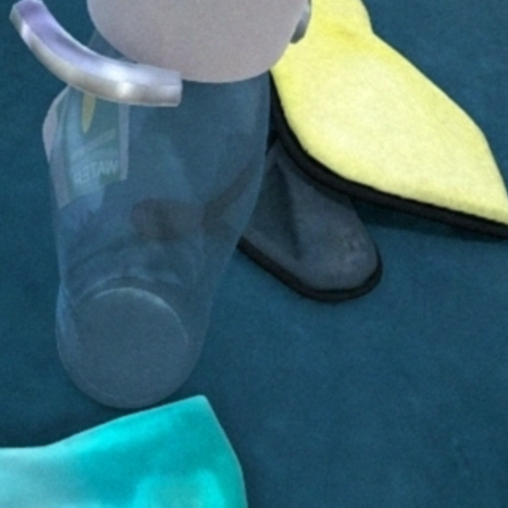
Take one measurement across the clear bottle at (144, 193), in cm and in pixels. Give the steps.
Actual span: about 4.3 cm
Endpoints: (51, 207), (261, 176)
Apparent span = sqrt((261 - 51)^2 + (207 - 176)^2) = 212 px
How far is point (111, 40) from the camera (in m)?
0.070
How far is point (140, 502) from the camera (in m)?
0.158
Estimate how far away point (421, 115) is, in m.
0.293
